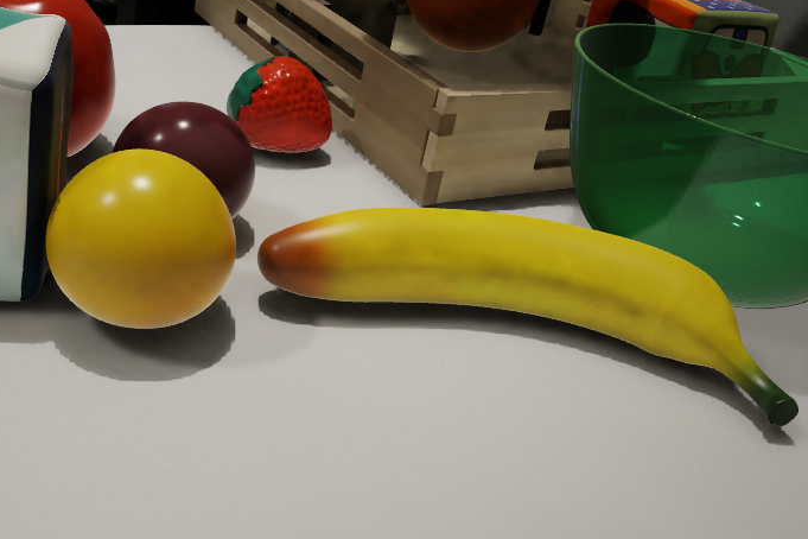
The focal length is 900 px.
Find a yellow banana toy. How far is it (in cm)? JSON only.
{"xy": [431, 255], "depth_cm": 31.5}
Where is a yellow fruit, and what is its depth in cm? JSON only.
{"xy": [114, 242], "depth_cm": 25.9}
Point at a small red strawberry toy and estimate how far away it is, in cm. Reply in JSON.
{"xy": [280, 106], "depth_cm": 40.9}
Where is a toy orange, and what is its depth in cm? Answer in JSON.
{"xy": [456, 1], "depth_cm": 44.0}
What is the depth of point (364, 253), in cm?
30.9
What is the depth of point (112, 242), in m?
0.259
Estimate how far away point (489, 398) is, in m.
0.291
